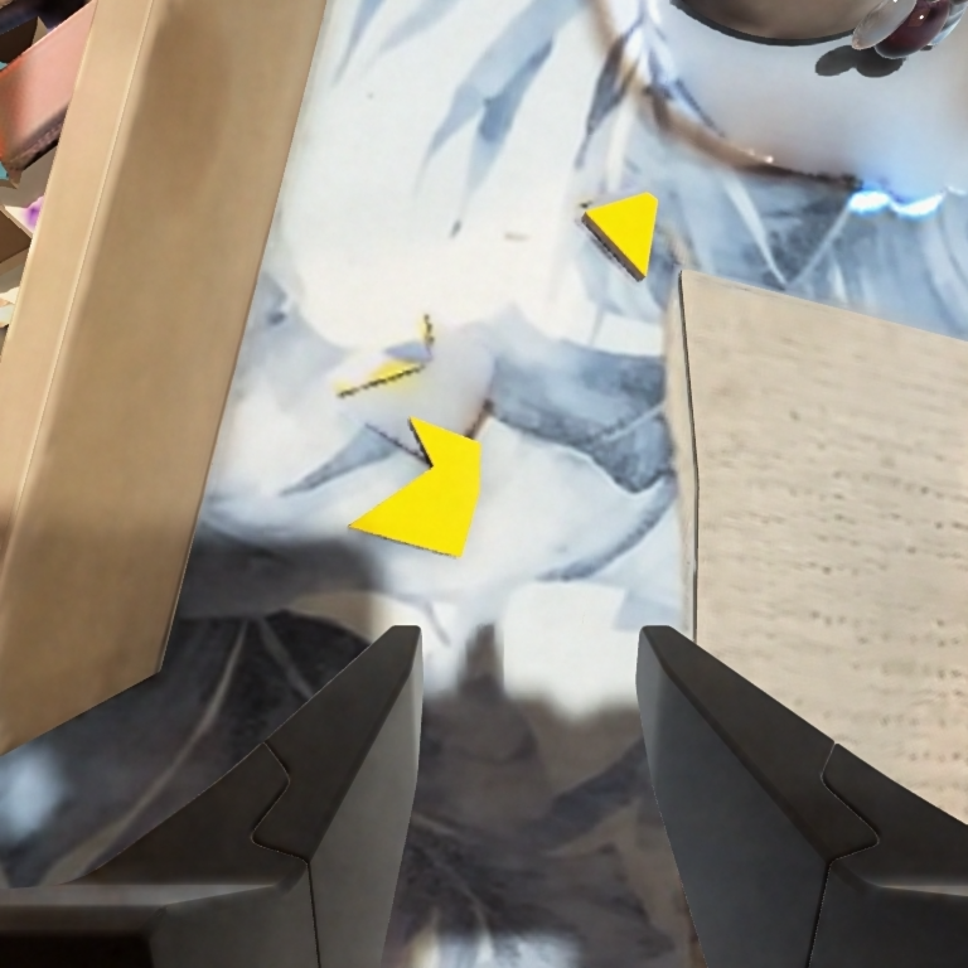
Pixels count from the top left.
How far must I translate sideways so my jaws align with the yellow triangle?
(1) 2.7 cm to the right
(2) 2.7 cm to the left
(1) 2.7 cm to the right
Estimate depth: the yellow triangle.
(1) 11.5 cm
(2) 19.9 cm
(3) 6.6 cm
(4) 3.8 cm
(2) 19.9 cm
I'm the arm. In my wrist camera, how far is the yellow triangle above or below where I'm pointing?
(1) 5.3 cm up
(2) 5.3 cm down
(1) 5.3 cm up
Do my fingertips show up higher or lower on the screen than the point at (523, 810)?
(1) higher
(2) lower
(1) higher
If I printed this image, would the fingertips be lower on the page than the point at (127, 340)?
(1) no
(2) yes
(2) yes
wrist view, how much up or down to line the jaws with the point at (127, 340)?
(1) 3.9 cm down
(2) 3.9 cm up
(2) 3.9 cm up
